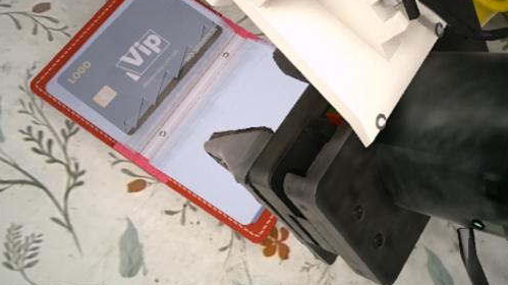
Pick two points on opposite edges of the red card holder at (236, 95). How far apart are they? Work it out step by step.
Physical span ≈ 10.5 cm
Edges: (142, 168), (238, 25)
Span in the image = √((238 − 142)² + (168 − 25)²) = 172 px
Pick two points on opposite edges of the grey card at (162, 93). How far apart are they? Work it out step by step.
Physical span ≈ 8.4 cm
Edges: (127, 134), (221, 27)
Span in the image = √((221 − 127)² + (134 − 27)²) = 142 px
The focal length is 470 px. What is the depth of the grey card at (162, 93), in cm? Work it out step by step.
Distance from the camera = focal length × physical span ÷ span in the image = 470 × 8.4 ÷ 142 = 27.8 cm
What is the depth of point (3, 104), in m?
0.268
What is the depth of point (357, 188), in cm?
15.0
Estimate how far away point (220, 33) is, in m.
0.278
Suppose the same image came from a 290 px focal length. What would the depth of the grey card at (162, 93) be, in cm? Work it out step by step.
Distance from the camera = focal length × physical span ÷ span in the image = 290 × 8.4 ÷ 142 = 17.2 cm
